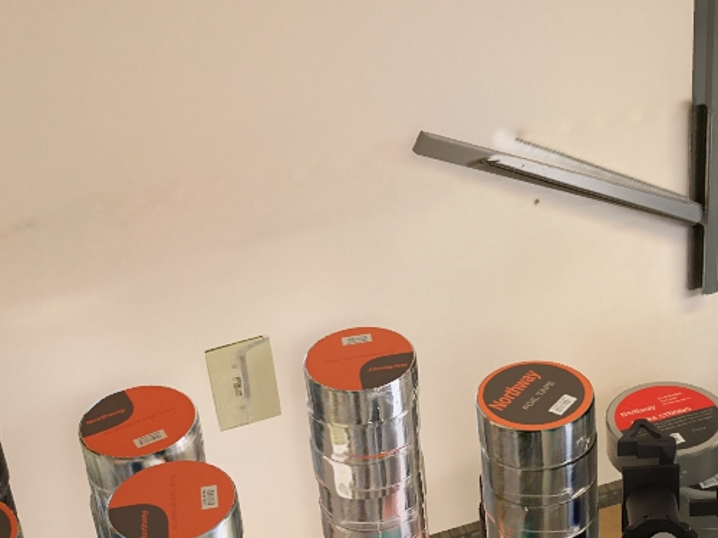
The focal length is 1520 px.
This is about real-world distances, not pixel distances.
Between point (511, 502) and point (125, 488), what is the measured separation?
1.323ft

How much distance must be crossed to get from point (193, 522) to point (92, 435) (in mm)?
190

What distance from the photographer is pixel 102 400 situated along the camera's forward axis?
1.637 m

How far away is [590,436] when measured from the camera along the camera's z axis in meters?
1.579

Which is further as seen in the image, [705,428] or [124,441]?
[705,428]

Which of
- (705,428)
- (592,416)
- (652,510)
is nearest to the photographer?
(592,416)

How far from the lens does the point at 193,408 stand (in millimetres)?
1612

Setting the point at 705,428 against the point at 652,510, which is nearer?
the point at 652,510

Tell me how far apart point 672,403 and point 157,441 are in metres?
0.664

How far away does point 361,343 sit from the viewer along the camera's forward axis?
1686 millimetres

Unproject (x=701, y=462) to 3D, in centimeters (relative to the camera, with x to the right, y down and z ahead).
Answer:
(40.6, 23.0, 179.2)

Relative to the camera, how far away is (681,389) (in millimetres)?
1888

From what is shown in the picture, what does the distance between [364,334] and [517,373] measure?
18.6cm

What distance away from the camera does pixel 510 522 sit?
1.613 metres

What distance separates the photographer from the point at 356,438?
1.646 meters

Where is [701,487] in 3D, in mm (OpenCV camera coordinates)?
(409, 261, 1805)

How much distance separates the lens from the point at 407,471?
1.694 metres

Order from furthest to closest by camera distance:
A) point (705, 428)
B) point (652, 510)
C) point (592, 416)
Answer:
point (705, 428)
point (652, 510)
point (592, 416)

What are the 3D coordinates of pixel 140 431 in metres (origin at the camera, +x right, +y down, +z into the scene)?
(-0.228, 0.169, 1.586)

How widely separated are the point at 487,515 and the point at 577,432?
0.163 metres

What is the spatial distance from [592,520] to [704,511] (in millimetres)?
172

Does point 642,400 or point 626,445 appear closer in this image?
point 626,445

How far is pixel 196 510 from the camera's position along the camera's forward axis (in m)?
1.471
